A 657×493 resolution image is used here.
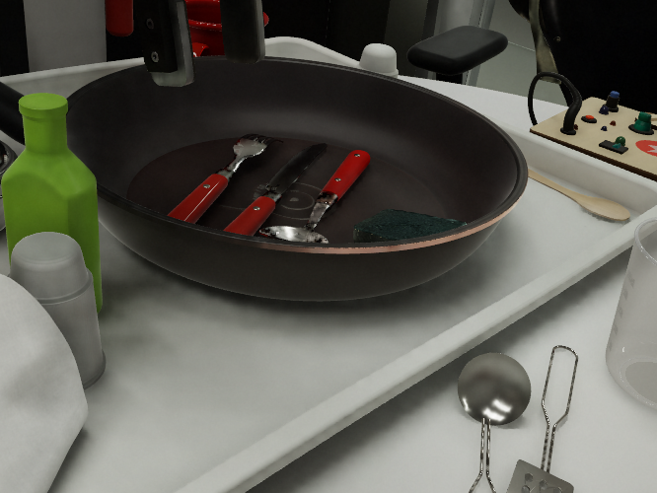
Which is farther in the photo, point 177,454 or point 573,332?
point 573,332

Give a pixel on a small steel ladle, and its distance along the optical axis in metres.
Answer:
(502, 397), 0.387 metres

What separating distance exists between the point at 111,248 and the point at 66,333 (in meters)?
0.13

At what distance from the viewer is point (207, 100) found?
63.0 centimetres

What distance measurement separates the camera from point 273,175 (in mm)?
574

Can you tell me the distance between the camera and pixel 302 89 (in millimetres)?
651

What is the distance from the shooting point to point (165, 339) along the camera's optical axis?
15.77 inches

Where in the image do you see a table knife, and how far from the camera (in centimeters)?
(282, 180), 55.7 centimeters

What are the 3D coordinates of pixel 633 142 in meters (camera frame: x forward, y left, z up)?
(0.678, -0.271, 0.092)

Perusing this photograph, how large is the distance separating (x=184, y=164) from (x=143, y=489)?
0.31 meters

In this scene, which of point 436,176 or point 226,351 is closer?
point 226,351

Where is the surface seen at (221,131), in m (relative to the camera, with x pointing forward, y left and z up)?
(0.629, 0.088, 0.094)

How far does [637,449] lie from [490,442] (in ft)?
0.25

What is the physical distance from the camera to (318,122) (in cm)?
65.2

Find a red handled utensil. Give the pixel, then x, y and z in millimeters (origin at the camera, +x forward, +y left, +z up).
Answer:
[349,174], at (566, -16, 54)

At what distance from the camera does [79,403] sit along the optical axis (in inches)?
12.77

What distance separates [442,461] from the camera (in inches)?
14.01

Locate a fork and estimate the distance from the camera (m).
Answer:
(202, 203), 0.500 m

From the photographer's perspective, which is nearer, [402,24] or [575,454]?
[575,454]

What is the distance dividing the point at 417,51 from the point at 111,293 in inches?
33.11

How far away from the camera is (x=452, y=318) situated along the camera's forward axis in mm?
448
